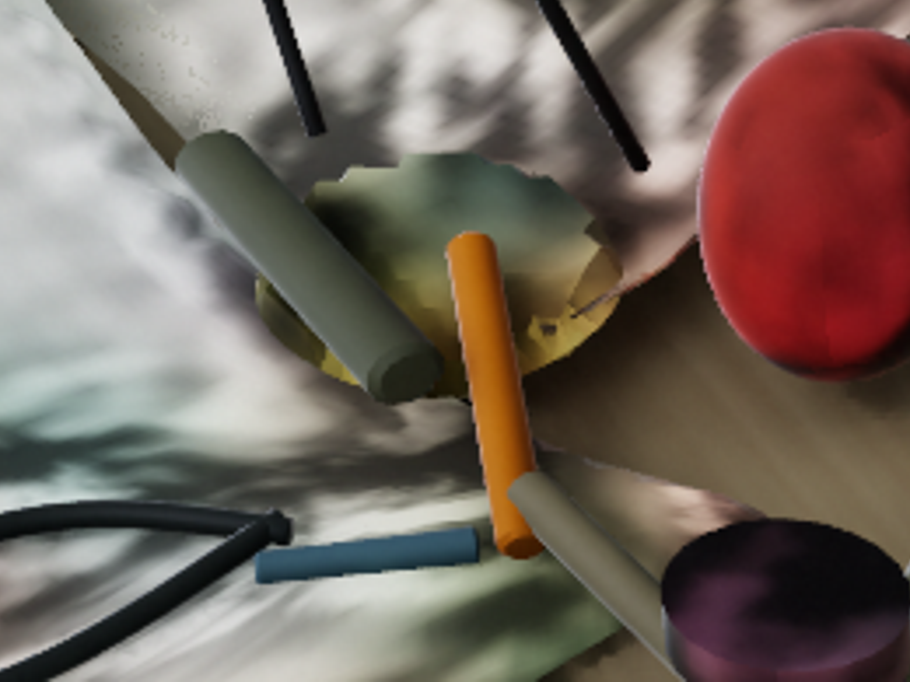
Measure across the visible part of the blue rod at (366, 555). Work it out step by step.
Real size ≈ 3.7 cm
Endpoints: (255, 567), (479, 544)
Apparent size = √((479 - 255)² + (567 - 544)²) = 225 px
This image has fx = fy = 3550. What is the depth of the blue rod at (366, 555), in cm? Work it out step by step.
Distance from the camera = focal length · real size / apparent size = 3550 · 3.7 / 225 = 58.4 cm
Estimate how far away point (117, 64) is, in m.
0.745
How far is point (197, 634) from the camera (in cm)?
58.2
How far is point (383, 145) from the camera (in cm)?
70.7
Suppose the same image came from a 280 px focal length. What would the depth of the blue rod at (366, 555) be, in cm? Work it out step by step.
Distance from the camera = focal length · real size / apparent size = 280 · 3.7 / 225 = 4.6 cm
